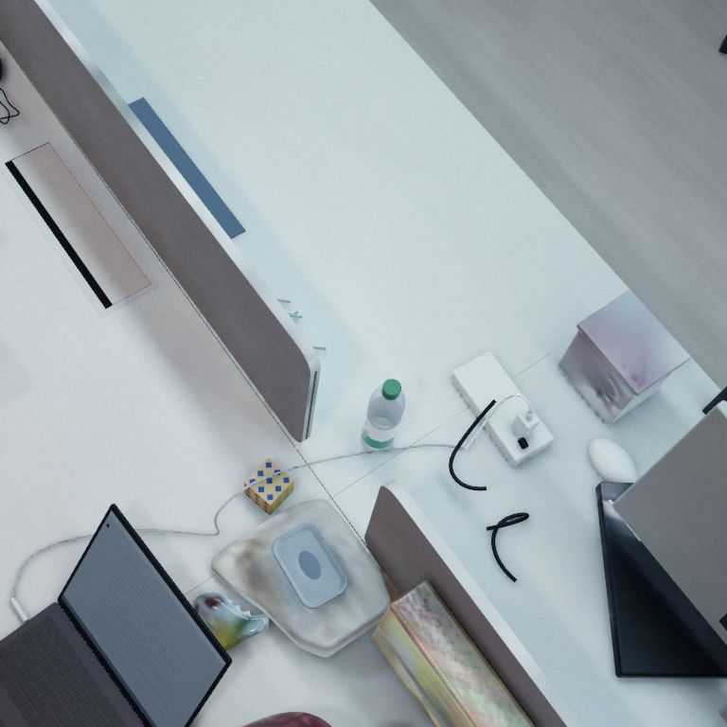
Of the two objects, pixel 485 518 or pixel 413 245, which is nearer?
pixel 485 518

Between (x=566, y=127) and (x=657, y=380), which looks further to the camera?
(x=566, y=127)

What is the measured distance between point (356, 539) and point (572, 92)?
77.93 inches

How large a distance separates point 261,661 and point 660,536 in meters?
0.639

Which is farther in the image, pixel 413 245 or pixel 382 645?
pixel 413 245

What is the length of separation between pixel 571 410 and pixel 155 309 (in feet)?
2.514

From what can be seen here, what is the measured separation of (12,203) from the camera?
73.71 inches

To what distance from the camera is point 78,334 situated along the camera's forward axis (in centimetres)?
177.1

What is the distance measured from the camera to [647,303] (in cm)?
279.2

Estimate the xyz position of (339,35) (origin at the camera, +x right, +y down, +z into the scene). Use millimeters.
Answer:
(-51, -692, 2124)

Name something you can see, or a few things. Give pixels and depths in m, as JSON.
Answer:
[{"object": "power strip", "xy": [525, 441], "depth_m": 1.713}, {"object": "pinkish-grey box", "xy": [611, 356], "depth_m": 1.670}, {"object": "rectangular box", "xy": [481, 701], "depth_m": 1.334}, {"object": "clear plastic bottle", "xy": [381, 410], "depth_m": 1.565}, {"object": "patterned toy cube", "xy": [261, 493], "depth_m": 1.619}]

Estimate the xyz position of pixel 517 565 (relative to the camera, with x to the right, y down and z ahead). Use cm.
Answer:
(25.5, 33.5, 166.9)

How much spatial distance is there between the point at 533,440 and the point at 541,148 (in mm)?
1492

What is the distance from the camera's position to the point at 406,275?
74.30 inches

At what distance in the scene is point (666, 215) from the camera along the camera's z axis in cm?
292.7

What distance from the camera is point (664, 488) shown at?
4.694ft

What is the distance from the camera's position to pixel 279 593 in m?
1.544

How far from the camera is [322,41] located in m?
2.113
